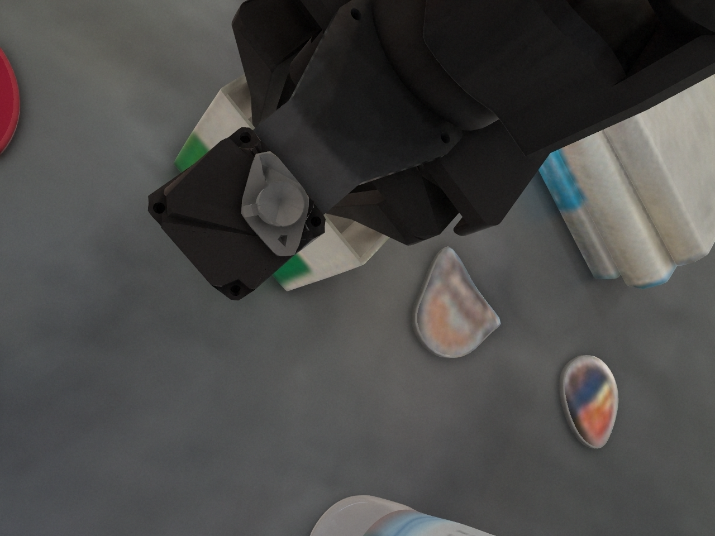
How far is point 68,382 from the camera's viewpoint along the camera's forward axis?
0.655 feet

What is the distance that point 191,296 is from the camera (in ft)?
0.76

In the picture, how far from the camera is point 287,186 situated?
0.08m

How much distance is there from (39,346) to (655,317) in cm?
46.4

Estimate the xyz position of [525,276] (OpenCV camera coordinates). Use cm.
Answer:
(12.2, 0.6, 36.2)

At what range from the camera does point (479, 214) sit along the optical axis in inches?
5.76

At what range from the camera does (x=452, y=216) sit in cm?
16.6

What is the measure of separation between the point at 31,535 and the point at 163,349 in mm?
80

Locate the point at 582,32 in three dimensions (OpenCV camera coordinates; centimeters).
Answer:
(4.5, -4.7, 10.1)

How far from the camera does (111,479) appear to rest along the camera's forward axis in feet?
0.66

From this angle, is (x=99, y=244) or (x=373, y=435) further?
(x=373, y=435)

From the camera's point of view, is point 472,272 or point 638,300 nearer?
point 472,272

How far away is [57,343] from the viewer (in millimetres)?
200

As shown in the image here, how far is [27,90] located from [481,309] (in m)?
0.27

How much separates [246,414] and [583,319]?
0.28 meters

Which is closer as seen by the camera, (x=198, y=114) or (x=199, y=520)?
(x=199, y=520)

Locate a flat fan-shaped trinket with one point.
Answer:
(443, 305)

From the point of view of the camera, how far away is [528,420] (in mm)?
334
